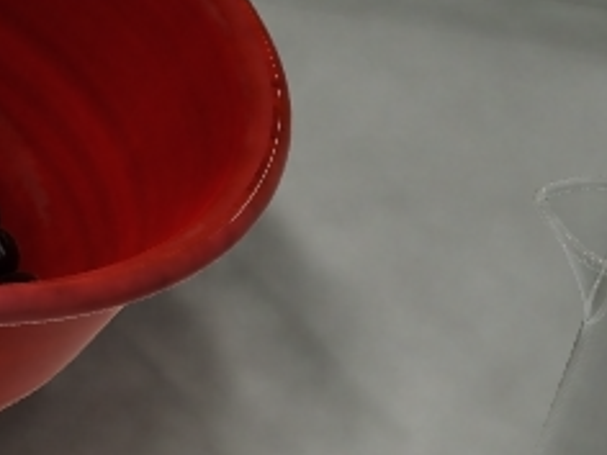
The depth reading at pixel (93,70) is 73.2 cm.
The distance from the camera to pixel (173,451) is 70.3 cm.
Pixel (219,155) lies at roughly 69.2 cm from the camera.
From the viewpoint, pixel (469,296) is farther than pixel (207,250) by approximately 11.3 cm.
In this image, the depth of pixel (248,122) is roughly 69.1 cm.
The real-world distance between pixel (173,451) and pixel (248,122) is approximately 5.6 cm.
